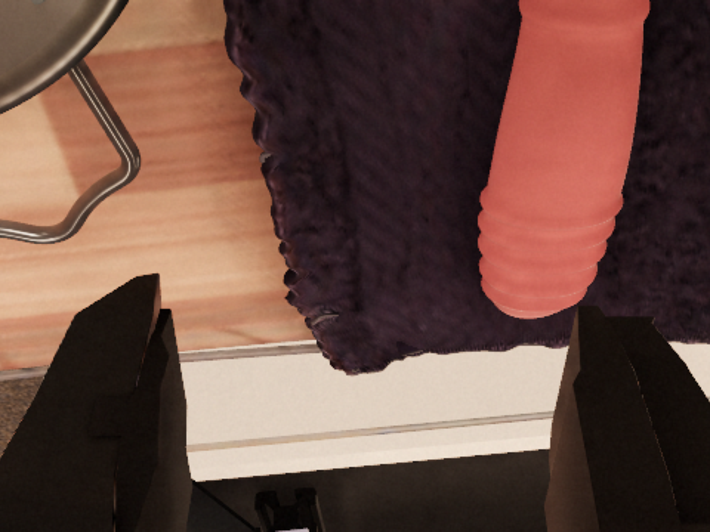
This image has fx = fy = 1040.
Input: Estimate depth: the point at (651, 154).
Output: It's about 174mm away.
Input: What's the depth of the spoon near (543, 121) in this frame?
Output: It's about 156mm away.
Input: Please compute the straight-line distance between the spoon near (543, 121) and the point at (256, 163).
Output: Around 55mm, point to point.
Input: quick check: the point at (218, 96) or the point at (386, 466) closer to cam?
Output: The point at (218, 96) sits closer.
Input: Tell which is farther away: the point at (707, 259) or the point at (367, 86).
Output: The point at (707, 259) is further.
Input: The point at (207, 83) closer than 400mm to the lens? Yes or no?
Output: yes
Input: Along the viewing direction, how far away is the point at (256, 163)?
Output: Somewhere near 186mm.
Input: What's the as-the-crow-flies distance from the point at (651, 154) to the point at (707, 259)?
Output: Somewhere around 27mm.
